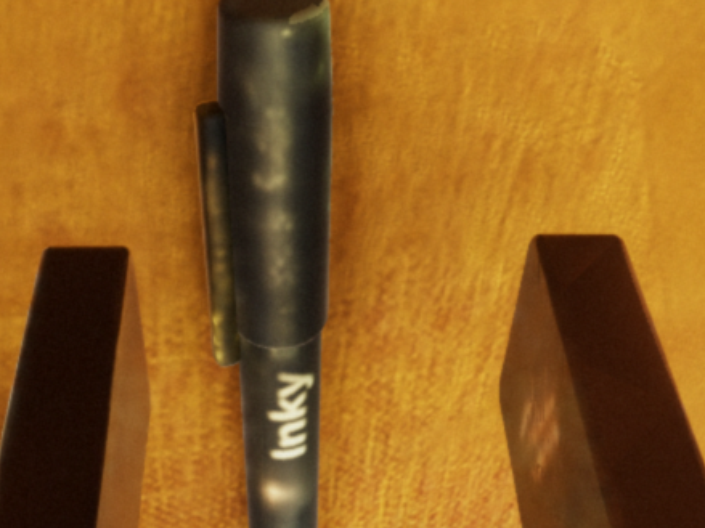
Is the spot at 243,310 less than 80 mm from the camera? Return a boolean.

False

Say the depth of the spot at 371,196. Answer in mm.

160 mm

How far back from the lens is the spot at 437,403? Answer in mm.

192 mm

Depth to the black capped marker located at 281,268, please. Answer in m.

0.144 m

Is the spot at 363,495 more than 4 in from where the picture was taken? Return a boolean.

True

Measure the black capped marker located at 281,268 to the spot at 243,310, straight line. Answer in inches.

0.4 in

